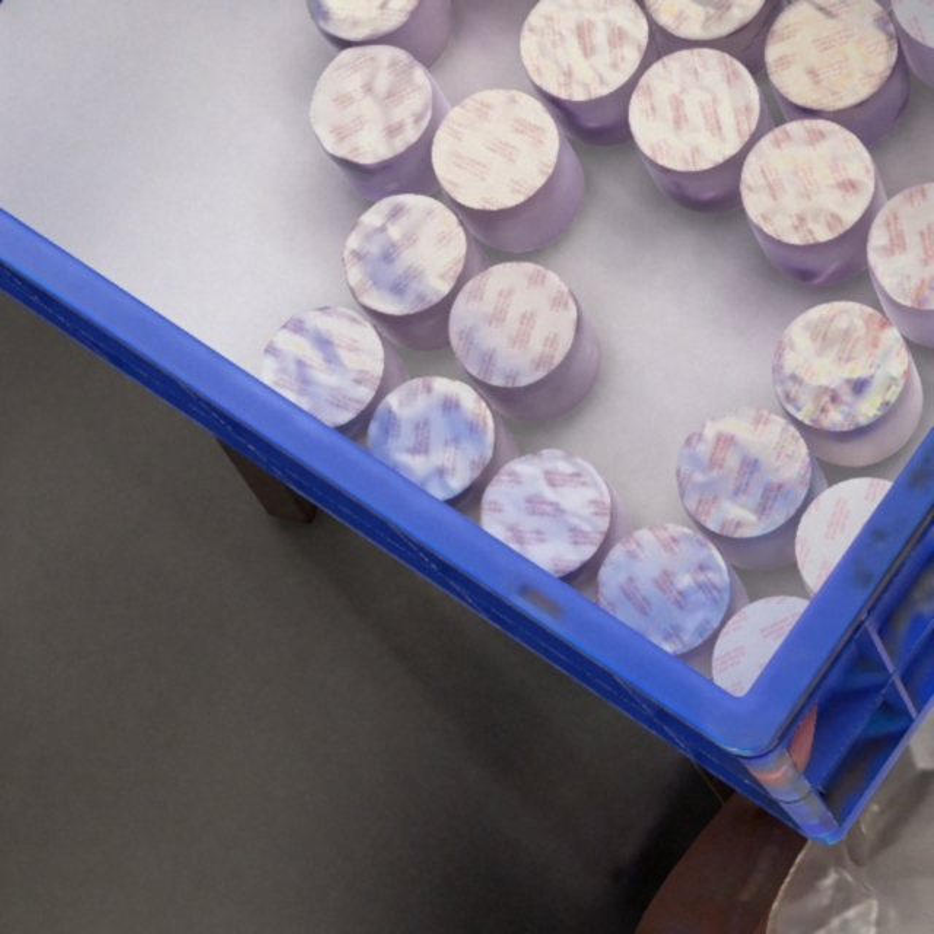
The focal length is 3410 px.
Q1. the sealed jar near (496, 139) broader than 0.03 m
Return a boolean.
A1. True

